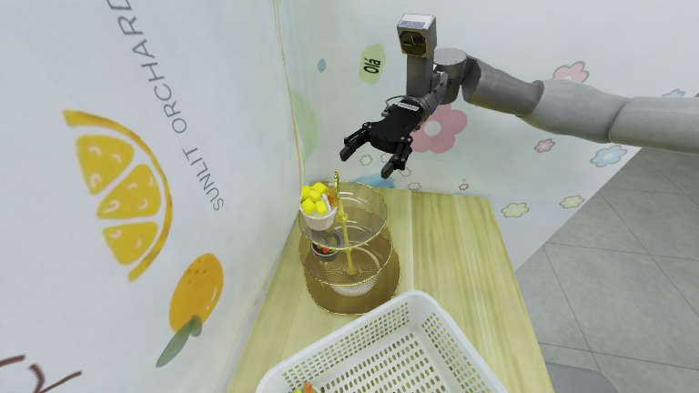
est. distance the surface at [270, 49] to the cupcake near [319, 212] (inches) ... 10.9
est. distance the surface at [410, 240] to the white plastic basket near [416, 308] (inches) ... 8.5
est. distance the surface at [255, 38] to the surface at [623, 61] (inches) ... 27.7
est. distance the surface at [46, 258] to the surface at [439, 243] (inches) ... 26.5
